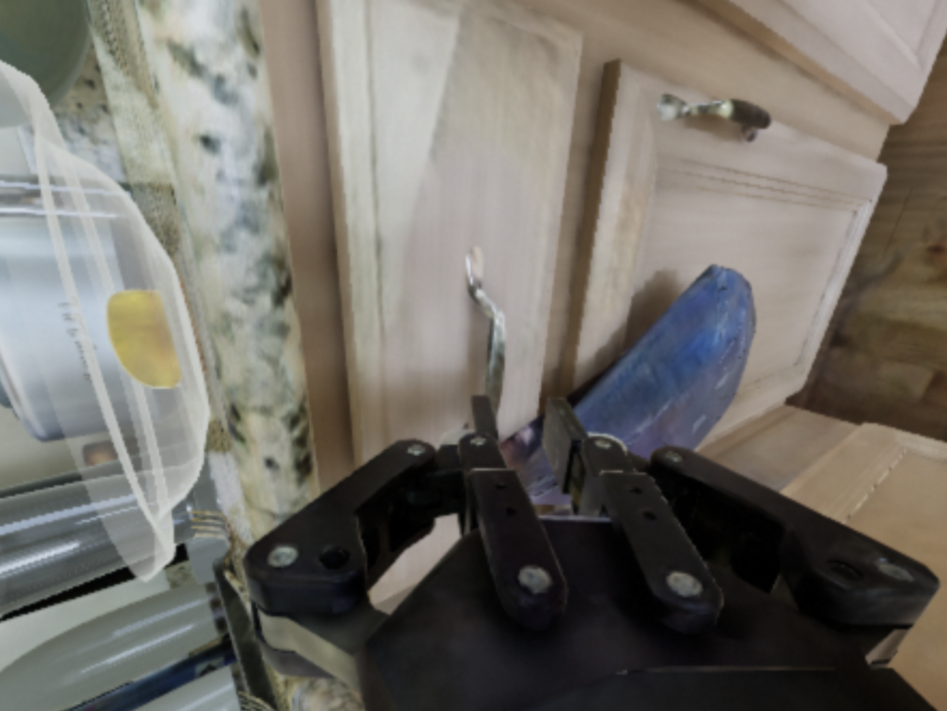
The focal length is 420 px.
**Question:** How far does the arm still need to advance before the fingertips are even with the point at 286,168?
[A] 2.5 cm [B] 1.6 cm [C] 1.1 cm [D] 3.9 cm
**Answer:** D

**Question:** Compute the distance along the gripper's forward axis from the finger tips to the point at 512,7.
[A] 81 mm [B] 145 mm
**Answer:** A

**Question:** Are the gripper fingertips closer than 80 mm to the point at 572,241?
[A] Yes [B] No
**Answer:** B

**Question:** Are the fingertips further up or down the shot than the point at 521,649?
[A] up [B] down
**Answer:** A

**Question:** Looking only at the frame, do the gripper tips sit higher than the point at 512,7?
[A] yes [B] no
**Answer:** B

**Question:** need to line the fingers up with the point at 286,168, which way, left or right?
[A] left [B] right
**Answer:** A

